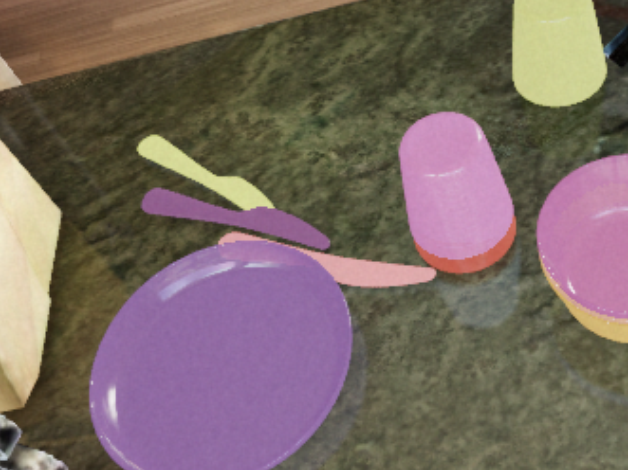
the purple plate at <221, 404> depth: 629 millimetres.
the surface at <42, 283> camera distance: 722 millimetres.
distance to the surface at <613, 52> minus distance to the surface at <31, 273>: -127 millimetres.
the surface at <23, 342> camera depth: 674 millimetres.
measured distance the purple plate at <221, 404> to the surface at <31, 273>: 187 millimetres.
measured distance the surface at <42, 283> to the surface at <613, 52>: 461 millimetres.
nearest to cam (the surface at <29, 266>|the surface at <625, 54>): The surface at <625, 54>.
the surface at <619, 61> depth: 585 millimetres.
